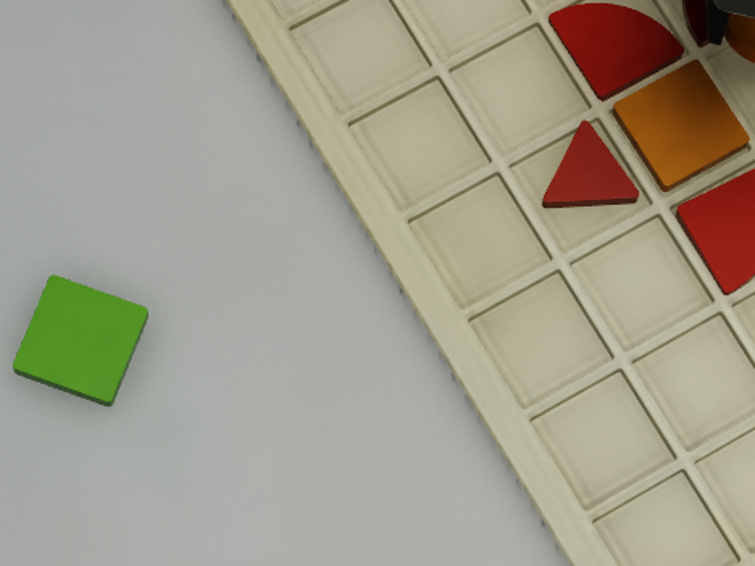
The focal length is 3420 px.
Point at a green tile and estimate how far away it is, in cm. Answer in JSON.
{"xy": [91, 362], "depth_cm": 82.8}
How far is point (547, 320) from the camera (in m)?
0.845
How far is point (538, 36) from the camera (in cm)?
86.9
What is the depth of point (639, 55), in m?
0.864
